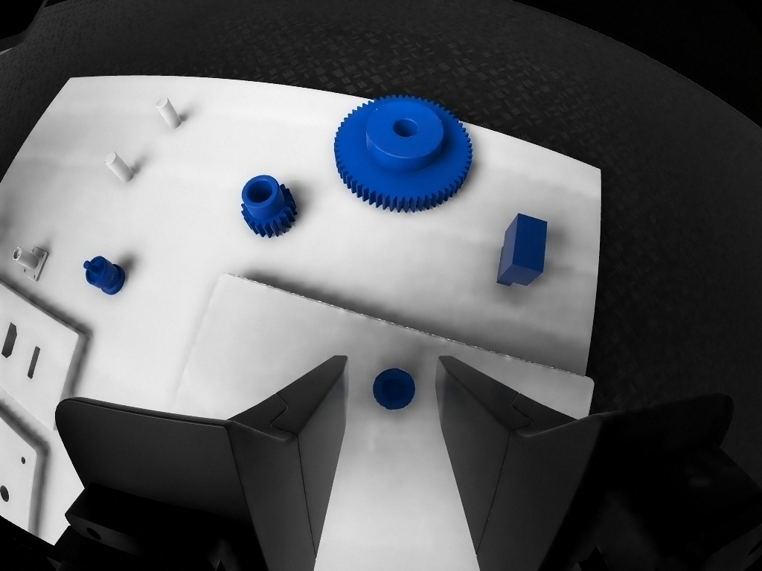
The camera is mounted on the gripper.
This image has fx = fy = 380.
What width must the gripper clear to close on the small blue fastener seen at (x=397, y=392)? 13 mm
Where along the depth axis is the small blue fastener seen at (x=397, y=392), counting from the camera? 115 mm
